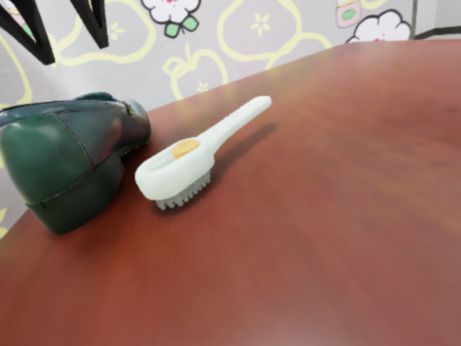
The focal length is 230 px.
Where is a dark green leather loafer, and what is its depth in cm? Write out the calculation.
Location: (48, 176)
Opposite edges: (63, 100), (96, 215)
Span in the image = √((96 - 63)² + (215 - 100)²) = 120 px
Actual span ≈ 10.6 cm
Distance = focal length × actual span / span in the image = 230 × 10.6 / 120 = 20.3 cm
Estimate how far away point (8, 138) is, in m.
0.18
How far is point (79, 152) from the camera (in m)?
0.20
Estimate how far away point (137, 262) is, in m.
0.15
